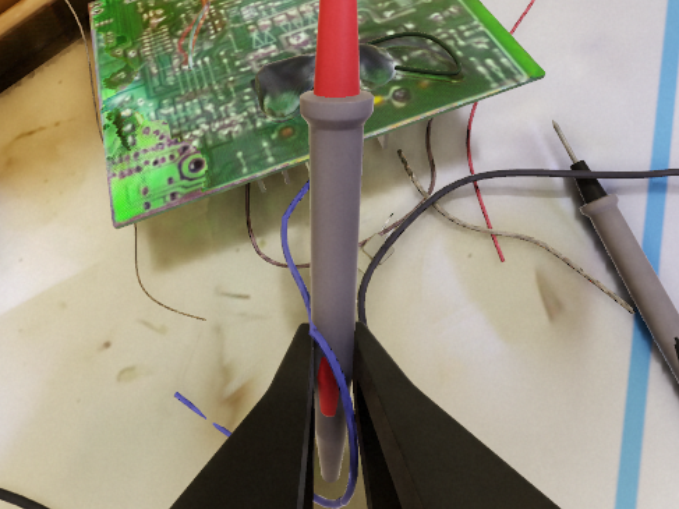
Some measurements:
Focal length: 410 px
Query: I need to know: is point (349, 495) over 0.07 m from the camera?
Result: Yes
Query: I need to know: is point (216, 67) over 0.3 m from the camera?
Result: No
Query: I need to know: is point (400, 441) over 0.1 m from the camera?
Result: No
Query: I need to know: is the grey multimeter probe at (332, 251) over 0.04 m from the camera?
Result: Yes
